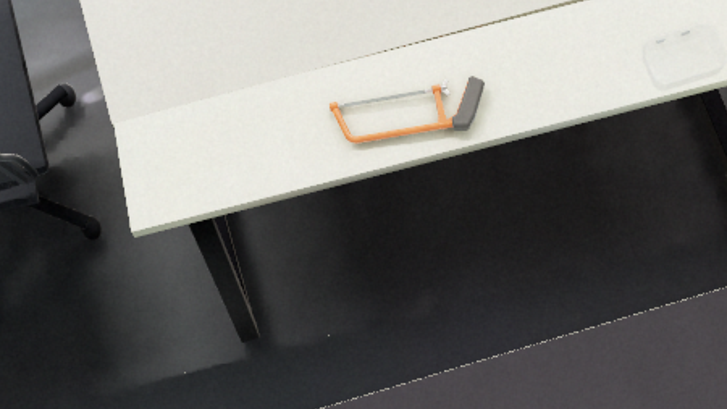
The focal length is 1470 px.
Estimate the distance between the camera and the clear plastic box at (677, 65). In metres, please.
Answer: 2.33 meters
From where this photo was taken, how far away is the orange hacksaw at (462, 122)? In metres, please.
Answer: 2.33 meters
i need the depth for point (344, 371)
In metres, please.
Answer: 2.99 meters
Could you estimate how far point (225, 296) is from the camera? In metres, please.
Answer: 2.76 meters
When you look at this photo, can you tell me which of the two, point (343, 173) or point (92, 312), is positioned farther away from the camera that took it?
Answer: Point (92, 312)
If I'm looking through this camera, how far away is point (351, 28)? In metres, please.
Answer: 2.43 meters
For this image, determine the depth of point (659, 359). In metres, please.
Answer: 2.96 meters
